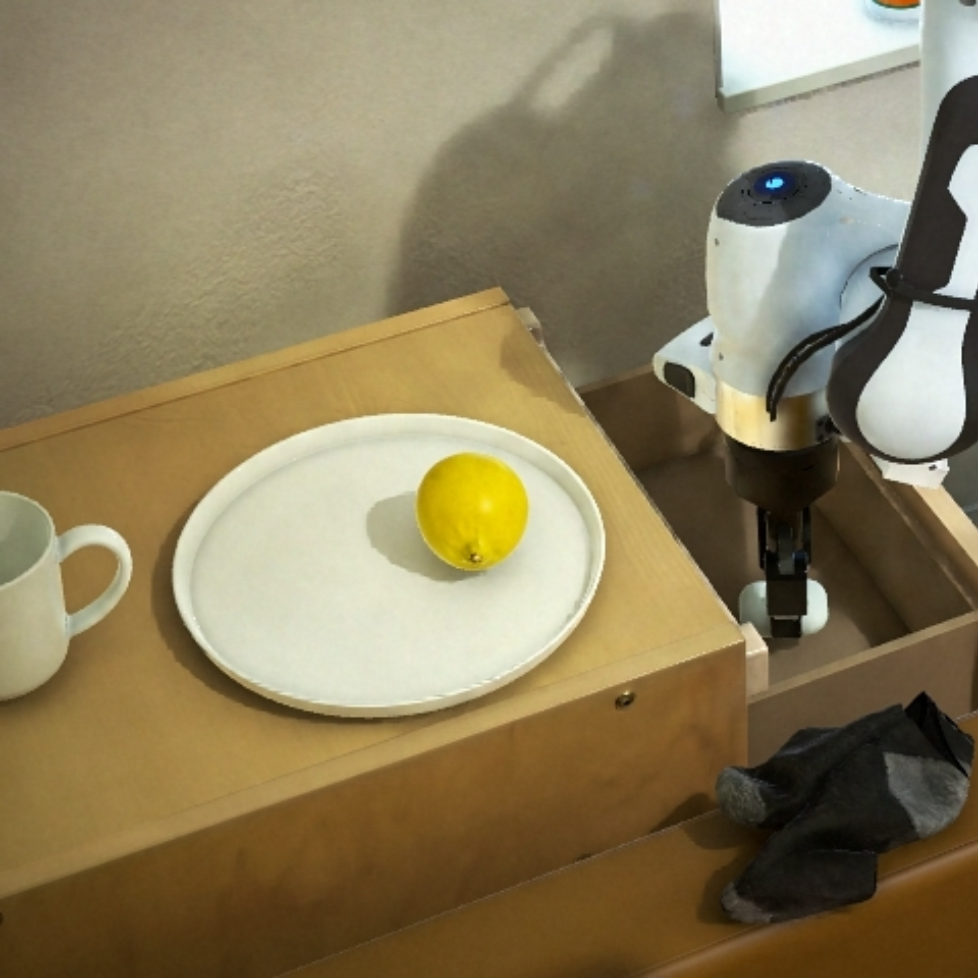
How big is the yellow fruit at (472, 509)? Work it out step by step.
Actual span ≈ 7.2 cm
Endpoints: (472, 452), (472, 569)
Apparent span = 569 - 452 = 117 px
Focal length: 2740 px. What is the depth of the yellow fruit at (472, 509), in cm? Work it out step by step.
Depth = focal length · actual span / apparent span = 2740 · 7.2 / 117 = 168.6 cm
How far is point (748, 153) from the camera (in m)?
2.079
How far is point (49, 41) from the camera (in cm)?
175.8
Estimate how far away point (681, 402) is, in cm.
200.6
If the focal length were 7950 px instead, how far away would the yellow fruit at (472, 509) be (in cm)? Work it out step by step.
Depth = focal length · actual span / apparent span = 7950 · 7.2 / 117 = 489.2 cm
